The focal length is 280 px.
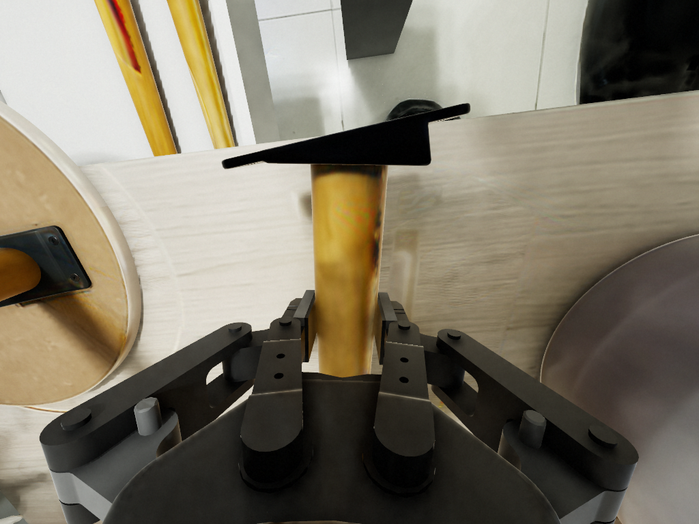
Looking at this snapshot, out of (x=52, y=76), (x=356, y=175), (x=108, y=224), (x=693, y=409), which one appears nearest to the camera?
(x=356, y=175)

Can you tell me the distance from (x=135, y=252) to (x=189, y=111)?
205 millimetres

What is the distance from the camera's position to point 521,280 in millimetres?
218

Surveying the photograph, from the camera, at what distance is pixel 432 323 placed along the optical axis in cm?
23.3

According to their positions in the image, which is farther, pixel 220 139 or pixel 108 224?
pixel 220 139

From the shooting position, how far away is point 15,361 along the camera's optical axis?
0.796 ft

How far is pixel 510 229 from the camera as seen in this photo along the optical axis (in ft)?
0.67

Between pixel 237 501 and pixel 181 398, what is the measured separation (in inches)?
1.69

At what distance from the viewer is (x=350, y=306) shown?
0.13 m

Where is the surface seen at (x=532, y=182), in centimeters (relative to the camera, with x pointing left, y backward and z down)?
(-12.7, -19.2, -5.5)

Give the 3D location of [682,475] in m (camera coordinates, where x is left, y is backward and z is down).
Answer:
(-0.159, -0.132, 0.102)

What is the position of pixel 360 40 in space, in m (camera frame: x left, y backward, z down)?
(-0.028, -0.696, -0.557)

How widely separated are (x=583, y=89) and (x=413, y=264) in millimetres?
988

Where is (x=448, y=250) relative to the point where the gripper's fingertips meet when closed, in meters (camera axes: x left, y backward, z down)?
(-0.077, -0.059, -0.036)

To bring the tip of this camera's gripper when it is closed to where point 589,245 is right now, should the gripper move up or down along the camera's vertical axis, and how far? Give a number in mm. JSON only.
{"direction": "up", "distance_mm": 39}

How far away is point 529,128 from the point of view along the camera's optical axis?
180 mm

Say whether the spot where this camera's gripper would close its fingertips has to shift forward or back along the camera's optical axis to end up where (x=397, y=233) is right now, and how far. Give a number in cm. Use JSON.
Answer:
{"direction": "forward", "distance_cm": 5.5}

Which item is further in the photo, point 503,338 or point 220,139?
point 220,139

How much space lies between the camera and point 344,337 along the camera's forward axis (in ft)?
0.44

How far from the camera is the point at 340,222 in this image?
0.11 meters

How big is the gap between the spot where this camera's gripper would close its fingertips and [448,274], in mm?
105

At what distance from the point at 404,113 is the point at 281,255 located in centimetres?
73.1

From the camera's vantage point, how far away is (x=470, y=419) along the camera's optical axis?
0.303ft

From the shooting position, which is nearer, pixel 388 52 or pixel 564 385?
pixel 564 385

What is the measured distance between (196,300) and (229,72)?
0.20 meters

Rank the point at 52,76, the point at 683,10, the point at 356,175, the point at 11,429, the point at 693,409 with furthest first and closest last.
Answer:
the point at 683,10 > the point at 52,76 > the point at 11,429 > the point at 693,409 > the point at 356,175

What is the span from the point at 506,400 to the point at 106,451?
0.10m
